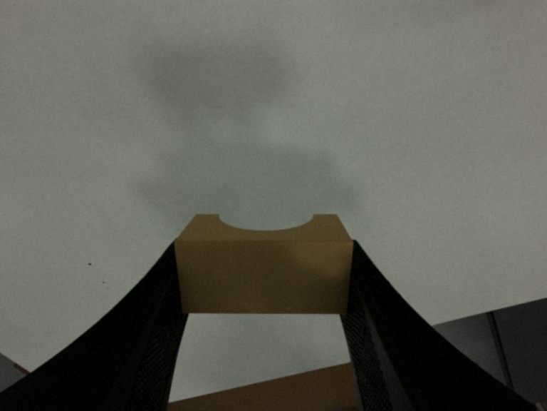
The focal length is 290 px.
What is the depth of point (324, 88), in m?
0.165
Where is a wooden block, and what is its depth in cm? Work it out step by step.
Pixel: (206, 262)
Edge pixels: (176, 264), (351, 264)
Size in pixels = 351 − 176 = 175 px
Actual size ≈ 5.8 cm
Distance = focal length × actual size ÷ size in pixels = 290 × 5.8 ÷ 175 = 9.6 cm
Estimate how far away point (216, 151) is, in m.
0.191
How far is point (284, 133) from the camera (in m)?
0.181
